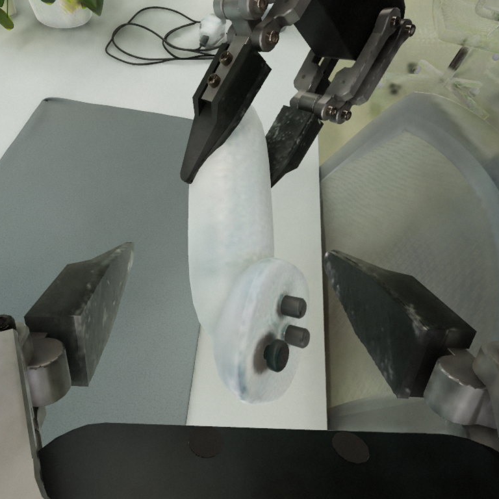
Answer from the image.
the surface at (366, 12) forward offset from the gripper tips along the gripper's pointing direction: 6cm.
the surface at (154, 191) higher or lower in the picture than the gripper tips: Higher.
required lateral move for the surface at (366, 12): Right.
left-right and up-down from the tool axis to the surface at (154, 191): Left: 9cm and down: 7cm.
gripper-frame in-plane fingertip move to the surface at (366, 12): Right: 6cm and up: 9cm.
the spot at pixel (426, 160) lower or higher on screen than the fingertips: Higher.
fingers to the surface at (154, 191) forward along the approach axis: 38cm.
